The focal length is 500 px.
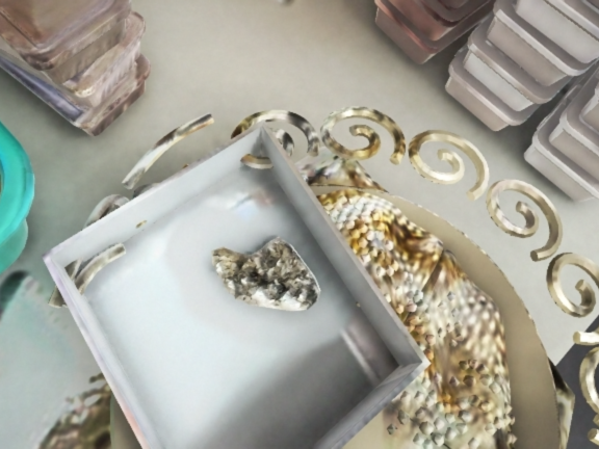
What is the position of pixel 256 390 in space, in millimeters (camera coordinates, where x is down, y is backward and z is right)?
(73, -219, -19)

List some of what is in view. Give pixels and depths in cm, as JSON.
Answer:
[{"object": "lidded box", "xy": [516, 45], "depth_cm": 32.2}]

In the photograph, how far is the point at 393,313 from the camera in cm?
20.5

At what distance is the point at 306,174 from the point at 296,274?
66 millimetres

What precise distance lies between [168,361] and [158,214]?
0.067 m

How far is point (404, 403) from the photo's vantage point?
23.5 centimetres

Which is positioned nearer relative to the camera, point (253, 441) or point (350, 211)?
point (253, 441)

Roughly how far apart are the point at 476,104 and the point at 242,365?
271 mm

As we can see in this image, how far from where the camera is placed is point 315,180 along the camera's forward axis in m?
0.266

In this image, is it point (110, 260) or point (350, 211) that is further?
point (350, 211)

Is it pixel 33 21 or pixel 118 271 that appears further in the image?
pixel 33 21

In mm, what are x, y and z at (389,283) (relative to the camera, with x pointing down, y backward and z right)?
(28, -245, 43)

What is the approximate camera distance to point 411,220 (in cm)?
26.8

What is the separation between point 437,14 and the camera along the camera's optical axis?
1.120ft

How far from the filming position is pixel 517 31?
0.309 meters

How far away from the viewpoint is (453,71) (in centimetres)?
36.8

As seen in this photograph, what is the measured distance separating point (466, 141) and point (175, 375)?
185 millimetres

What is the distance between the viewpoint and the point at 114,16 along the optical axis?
26.8cm
